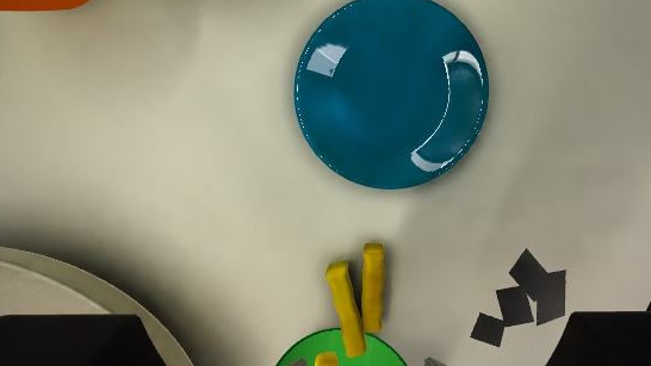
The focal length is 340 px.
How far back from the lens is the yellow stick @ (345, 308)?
18.9 centimetres.

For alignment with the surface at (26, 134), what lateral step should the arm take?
18.2 centimetres to the left.

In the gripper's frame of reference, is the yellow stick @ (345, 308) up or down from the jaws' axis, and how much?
1.6 centimetres down.

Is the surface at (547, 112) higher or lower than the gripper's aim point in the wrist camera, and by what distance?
8.8 centimetres up.

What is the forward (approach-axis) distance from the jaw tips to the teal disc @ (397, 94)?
7.8 centimetres.

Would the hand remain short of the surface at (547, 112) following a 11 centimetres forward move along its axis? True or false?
False.

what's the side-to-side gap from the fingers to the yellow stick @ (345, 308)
1.2 centimetres to the left.

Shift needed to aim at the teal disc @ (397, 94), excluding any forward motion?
1.7 centimetres to the right, then 9.8 centimetres up.

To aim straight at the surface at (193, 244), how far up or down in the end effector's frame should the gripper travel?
1.4 centimetres up.

